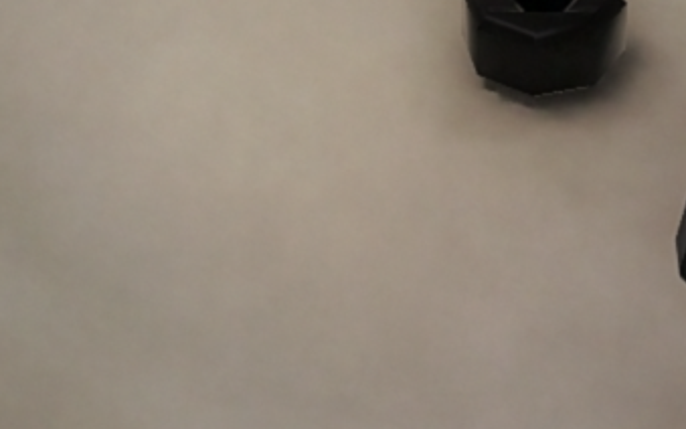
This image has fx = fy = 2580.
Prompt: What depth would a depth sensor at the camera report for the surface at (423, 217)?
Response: 11.3 inches

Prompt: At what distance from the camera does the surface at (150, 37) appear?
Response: 12.3 inches

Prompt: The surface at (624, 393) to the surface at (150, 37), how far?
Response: 3.1 inches

